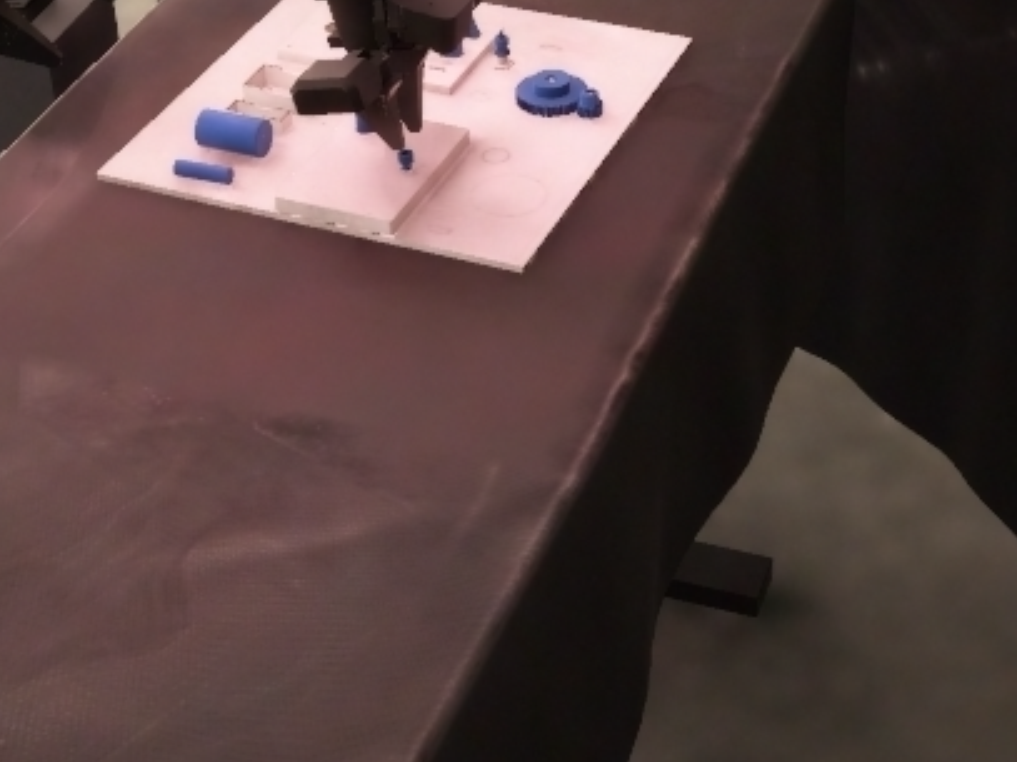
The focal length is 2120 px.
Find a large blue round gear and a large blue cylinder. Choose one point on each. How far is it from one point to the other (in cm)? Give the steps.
Large blue round gear: pixel (533, 96), depth ≈ 180.2 cm
Large blue cylinder: pixel (253, 136), depth ≈ 174.4 cm
Offset across the image ≈ 23.7 cm
Depth offset = 180.2 - 174.4 = 5.8 cm
Distance = sqrt(offset across the image^2 + depth offset^2) = sqrt(23.7^2 + 5.8^2) = 24.4 cm
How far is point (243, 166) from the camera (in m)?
1.757
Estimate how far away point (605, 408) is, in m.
1.479
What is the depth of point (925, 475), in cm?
253.9
